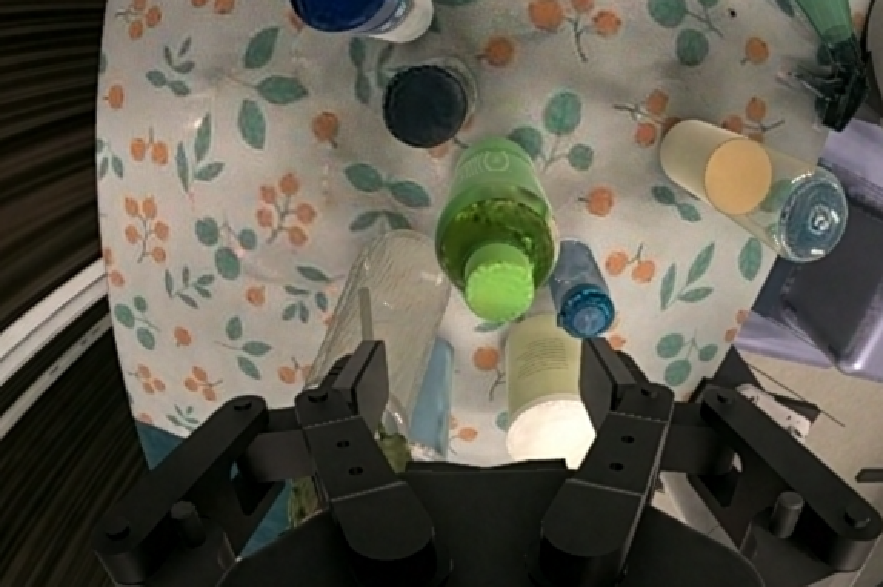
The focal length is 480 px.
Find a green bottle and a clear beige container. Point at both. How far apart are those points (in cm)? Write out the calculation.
Green bottle: at (489, 212), depth: about 21.1 cm
Clear beige container: at (760, 189), depth: about 22.4 cm
Difference in the image plane: about 14.7 cm
Depth difference = 22.4 - 21.1 = 1.3 cm
Total distance = sqrt(difference in the image plane^2 + depth difference^2) = sqrt(14.7^2 + 1.3^2) = 14.8 cm
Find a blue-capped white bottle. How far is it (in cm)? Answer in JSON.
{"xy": [420, 8], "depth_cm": 26.4}
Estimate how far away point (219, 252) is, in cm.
40.9
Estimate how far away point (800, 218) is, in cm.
20.9
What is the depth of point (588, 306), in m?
0.321
